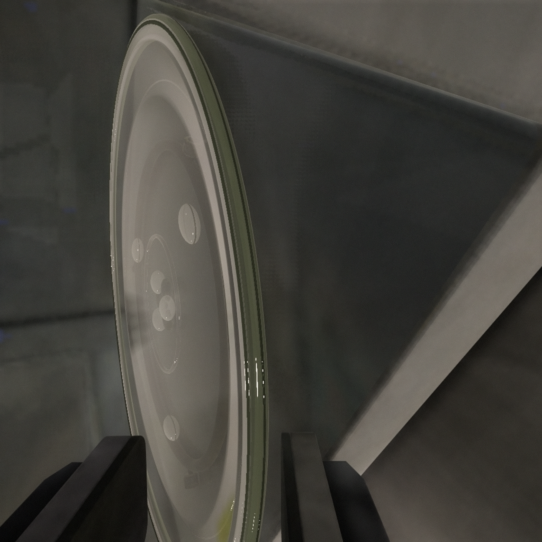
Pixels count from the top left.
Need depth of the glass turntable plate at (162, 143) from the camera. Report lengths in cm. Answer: 15.0cm.
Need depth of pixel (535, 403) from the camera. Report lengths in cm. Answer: 7.8cm.
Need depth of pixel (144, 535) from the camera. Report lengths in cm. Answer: 6.4cm.
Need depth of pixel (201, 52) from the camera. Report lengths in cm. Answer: 13.4cm.
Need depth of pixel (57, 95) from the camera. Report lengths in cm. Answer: 23.4cm.
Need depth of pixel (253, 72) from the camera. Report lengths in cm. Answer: 10.0cm.
